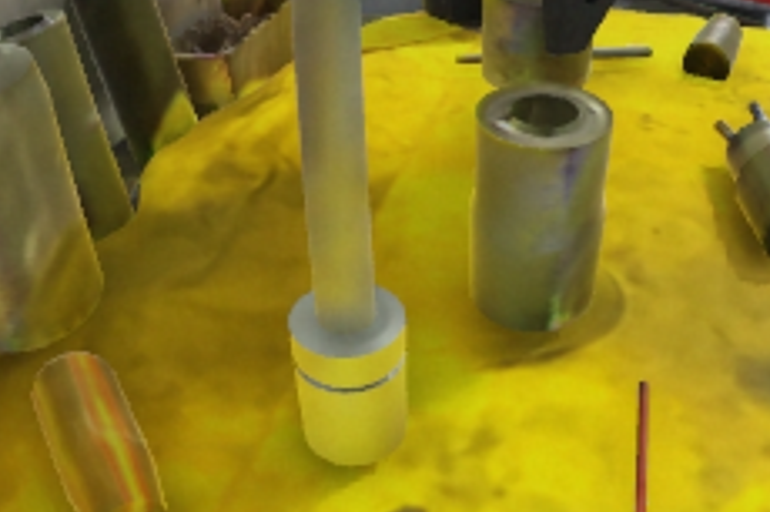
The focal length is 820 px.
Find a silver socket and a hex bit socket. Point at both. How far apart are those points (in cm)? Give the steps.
Silver socket: pixel (530, 168), depth ≈ 16.8 cm
Hex bit socket: pixel (349, 332), depth ≈ 15.1 cm
Difference across the image ≈ 4.7 cm
Depth difference = 16.8 − 15.1 = 1.7 cm
Total distance = √(difference across the image² + depth difference²) = √(4.7² + 1.7²) = 5.0 cm
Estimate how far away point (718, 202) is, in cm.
24.3
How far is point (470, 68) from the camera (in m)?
0.315
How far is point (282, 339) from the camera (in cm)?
19.8
